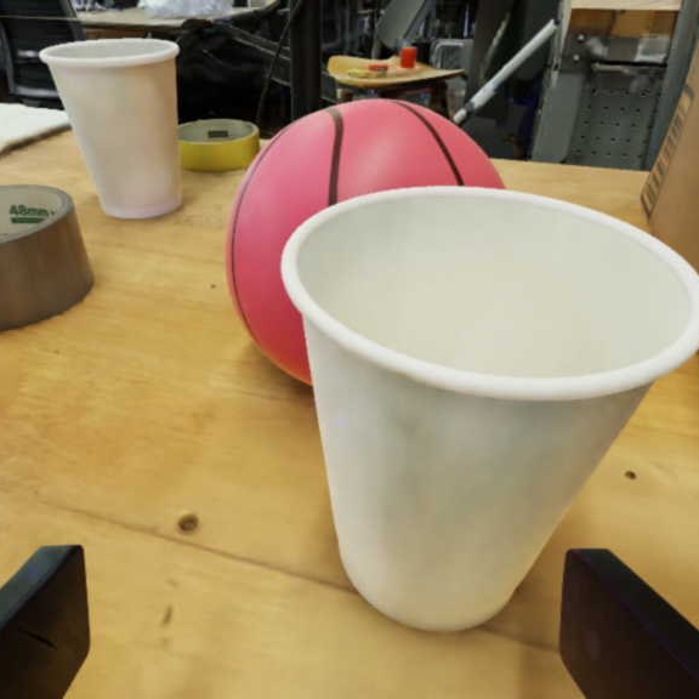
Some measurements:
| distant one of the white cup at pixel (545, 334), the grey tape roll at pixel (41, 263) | the grey tape roll |
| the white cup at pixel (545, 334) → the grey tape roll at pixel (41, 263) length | 24.8 cm |
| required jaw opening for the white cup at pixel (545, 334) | 8.1 cm |
